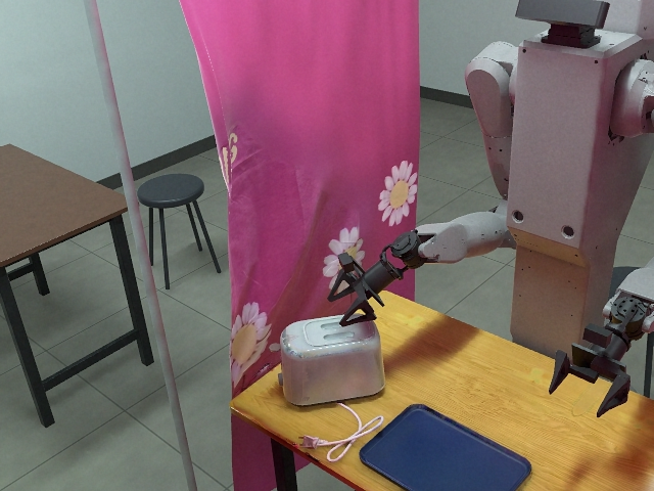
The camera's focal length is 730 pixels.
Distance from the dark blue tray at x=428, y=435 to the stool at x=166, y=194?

2.16 metres

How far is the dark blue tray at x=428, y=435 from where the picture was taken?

1.59 metres

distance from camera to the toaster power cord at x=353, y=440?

1.58 metres

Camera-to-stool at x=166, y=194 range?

3.40 metres

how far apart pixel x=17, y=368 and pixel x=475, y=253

2.19 metres

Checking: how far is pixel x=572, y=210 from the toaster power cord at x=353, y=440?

0.68 metres

